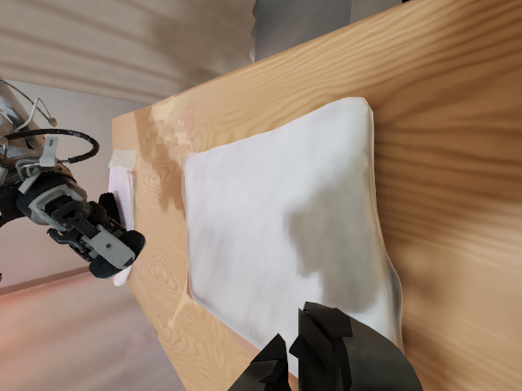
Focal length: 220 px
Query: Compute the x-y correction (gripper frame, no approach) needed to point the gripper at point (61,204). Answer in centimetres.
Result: 24.3 left / 6.4 up
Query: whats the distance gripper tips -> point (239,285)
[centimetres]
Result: 12.2
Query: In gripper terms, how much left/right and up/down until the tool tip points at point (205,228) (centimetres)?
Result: 8.5 left / 3.7 up
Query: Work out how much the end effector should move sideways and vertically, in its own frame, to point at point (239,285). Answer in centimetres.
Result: 4.0 left / 1.2 down
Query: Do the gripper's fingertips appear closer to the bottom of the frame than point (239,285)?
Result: yes
